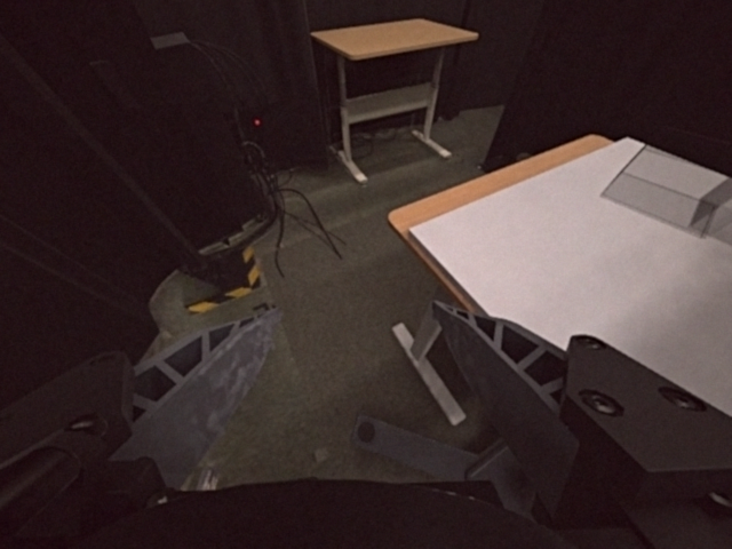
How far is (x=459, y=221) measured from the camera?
0.511m

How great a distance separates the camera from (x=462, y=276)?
1.400 ft

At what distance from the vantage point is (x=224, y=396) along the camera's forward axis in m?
0.076

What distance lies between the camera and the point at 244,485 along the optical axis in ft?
0.062

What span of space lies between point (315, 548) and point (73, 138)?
1.203 meters

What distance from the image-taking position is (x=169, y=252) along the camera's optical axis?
1104 mm

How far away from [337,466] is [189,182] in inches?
52.18

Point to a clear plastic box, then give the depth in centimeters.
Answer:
[685, 198], 45.5 centimeters

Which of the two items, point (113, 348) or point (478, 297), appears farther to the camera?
point (113, 348)

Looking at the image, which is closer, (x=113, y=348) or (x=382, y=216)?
(x=113, y=348)

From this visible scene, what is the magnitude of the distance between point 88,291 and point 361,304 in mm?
1002

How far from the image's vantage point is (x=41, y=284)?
2.195ft

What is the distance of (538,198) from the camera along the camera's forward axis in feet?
1.812

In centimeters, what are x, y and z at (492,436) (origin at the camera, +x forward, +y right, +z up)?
(85.4, 45.9, -58.8)

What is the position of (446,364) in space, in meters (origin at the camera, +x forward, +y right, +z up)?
(1.001, 0.343, -0.382)

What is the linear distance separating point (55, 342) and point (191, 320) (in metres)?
0.433

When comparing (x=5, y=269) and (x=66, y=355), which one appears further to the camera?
(x=66, y=355)

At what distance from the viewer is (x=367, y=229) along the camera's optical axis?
1480 mm
